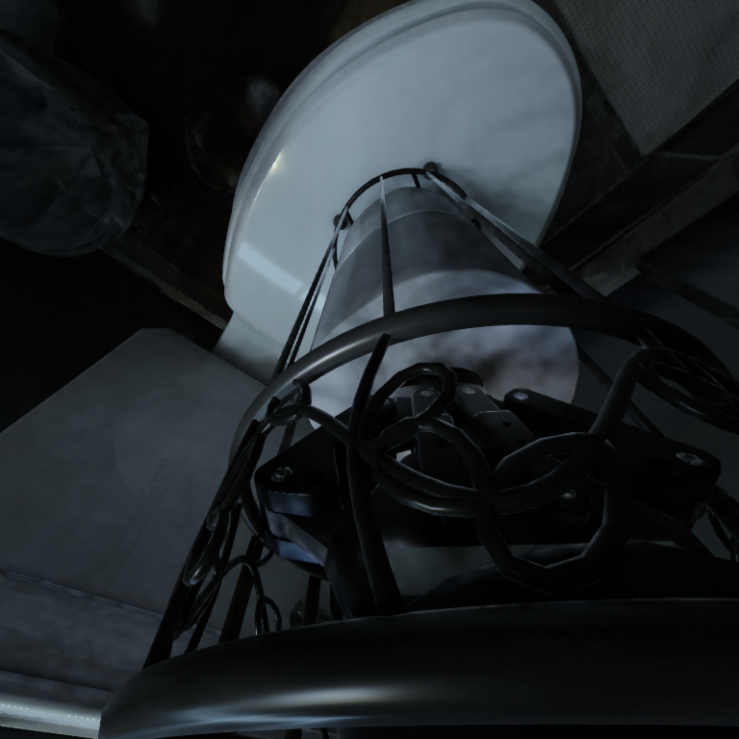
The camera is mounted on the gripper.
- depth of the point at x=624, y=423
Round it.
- 10 centimeters
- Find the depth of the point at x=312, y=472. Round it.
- 9 centimeters
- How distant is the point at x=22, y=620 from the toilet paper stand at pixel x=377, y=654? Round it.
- 37 centimeters
